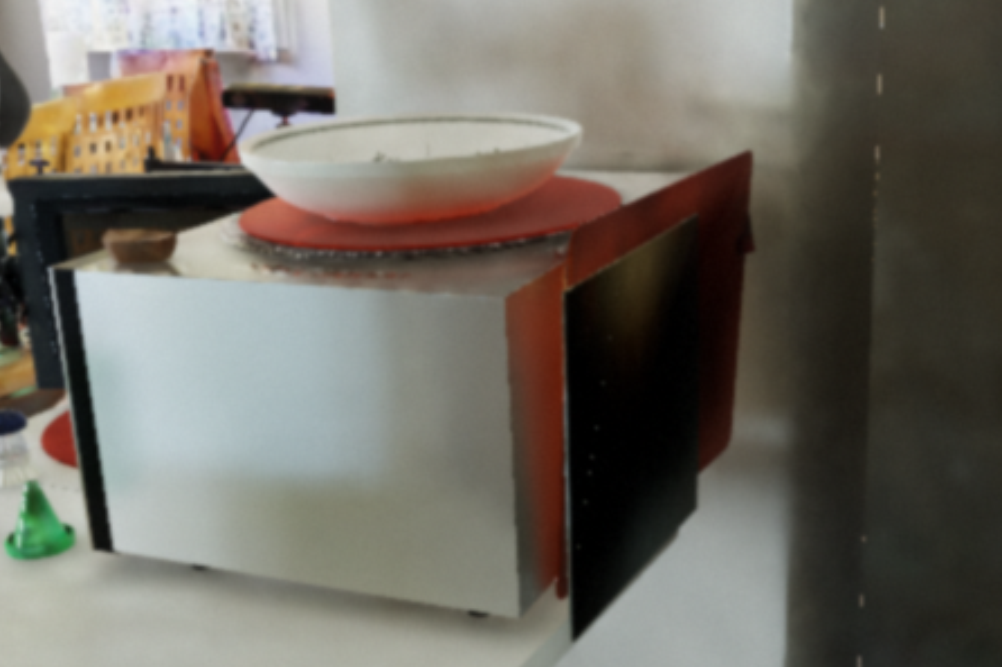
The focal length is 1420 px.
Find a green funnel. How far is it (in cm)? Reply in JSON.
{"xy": [57, 537], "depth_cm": 142.6}
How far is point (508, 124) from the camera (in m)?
1.485
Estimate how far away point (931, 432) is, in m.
1.544
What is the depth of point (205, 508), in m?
1.286
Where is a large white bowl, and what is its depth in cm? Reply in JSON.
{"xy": [369, 187], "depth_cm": 123.6}
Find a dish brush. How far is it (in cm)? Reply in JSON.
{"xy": [1, 450], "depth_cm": 159.6}
